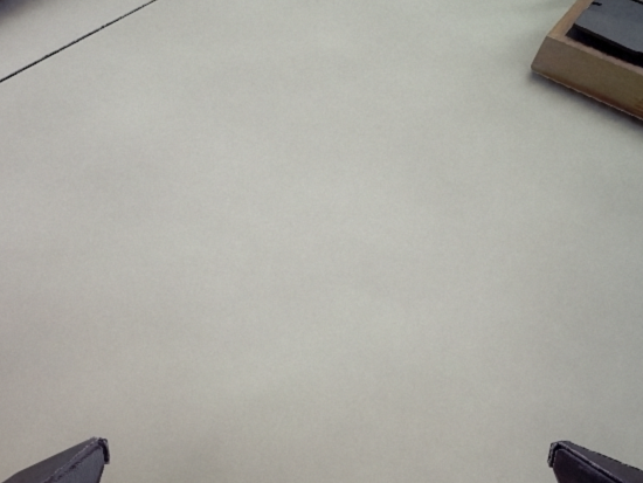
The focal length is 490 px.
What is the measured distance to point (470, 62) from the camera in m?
0.338

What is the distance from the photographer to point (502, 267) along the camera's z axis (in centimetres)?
22.7

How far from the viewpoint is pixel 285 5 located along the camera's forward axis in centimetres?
35.5

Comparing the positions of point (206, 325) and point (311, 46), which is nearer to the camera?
point (206, 325)

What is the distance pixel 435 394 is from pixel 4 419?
0.493 ft

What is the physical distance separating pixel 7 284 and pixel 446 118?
0.242 meters

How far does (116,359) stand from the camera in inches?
6.86

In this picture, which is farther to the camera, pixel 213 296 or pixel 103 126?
pixel 103 126

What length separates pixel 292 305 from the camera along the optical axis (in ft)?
0.652

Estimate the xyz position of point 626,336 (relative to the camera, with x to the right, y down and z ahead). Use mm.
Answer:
(131, 41, 213)

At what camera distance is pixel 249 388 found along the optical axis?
0.175 metres

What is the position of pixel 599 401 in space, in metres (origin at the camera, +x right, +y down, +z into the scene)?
(0.108, 0.062, 0.191)

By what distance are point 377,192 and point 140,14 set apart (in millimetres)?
208

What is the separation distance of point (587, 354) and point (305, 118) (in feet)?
0.595

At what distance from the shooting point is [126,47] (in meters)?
0.296

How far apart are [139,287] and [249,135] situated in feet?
0.350

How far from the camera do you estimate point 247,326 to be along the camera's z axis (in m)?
0.190

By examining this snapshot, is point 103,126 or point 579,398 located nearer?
point 579,398

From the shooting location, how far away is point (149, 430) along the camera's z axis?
0.527 ft

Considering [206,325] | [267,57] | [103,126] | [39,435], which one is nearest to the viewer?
[39,435]

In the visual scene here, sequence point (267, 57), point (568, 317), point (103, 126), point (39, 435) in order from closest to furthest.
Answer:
point (39, 435)
point (568, 317)
point (103, 126)
point (267, 57)

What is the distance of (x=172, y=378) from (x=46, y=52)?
0.222m

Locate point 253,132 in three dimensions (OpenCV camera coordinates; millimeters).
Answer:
(-37, -59, 263)
